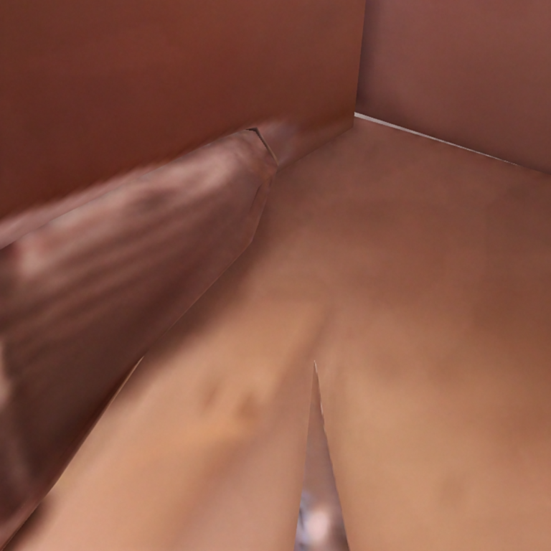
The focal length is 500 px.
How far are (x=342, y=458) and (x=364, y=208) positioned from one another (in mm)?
104

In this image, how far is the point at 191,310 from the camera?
200mm

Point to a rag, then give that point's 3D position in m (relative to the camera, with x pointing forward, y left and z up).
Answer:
(138, 237), at (0.170, 0.047, 0.013)

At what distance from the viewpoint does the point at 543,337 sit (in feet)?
0.614

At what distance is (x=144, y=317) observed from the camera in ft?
0.549

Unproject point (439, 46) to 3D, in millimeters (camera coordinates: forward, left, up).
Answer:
(197, -64, 90)

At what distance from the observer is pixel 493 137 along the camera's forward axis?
21.9 centimetres

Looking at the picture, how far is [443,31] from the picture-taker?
0.191 meters

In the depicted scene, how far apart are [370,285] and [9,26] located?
145 millimetres

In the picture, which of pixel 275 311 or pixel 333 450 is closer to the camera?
pixel 333 450

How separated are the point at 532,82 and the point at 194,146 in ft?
0.428

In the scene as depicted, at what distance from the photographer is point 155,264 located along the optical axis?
170mm

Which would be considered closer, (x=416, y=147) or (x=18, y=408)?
(x=18, y=408)

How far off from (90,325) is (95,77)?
7.5 cm

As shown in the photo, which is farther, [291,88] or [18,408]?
[291,88]

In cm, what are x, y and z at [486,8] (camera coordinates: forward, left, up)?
(17.6, -7.4, 9.4)

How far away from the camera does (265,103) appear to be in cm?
19.1

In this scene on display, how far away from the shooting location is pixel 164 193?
0.177 meters
